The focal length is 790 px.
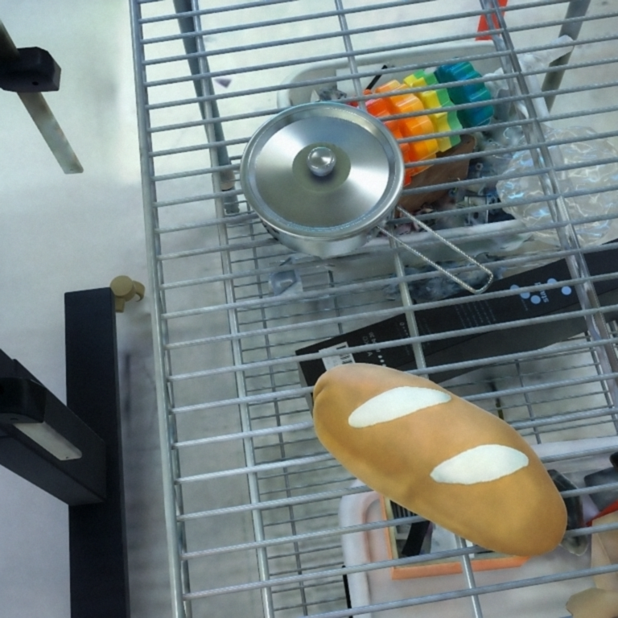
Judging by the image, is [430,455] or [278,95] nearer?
[430,455]

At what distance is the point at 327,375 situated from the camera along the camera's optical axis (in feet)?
1.36

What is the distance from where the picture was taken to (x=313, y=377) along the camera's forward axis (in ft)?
3.13

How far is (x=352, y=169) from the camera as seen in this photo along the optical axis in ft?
1.55

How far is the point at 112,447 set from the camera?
1.08 metres

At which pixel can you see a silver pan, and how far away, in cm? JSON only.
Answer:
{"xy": [341, 245], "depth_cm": 46.8}

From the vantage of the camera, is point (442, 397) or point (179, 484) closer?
point (442, 397)

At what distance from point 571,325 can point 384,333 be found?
0.857 ft

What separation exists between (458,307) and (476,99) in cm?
26.1

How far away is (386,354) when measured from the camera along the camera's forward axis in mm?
962

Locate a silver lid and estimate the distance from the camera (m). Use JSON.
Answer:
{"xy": [305, 166], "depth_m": 0.474}

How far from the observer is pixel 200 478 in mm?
432

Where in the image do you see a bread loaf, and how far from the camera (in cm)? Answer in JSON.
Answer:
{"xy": [442, 458], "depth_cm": 37.6}

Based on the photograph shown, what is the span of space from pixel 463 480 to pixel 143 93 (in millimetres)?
340

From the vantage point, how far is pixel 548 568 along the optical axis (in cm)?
80.8

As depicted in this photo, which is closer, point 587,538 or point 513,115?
point 587,538

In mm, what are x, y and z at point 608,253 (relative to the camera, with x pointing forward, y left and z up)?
(1003, -379, 70)

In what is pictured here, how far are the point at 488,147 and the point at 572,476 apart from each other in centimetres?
52.8

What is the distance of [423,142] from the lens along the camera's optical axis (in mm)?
978

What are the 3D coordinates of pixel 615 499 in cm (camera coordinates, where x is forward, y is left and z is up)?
(83.0, -32.1, -19.9)
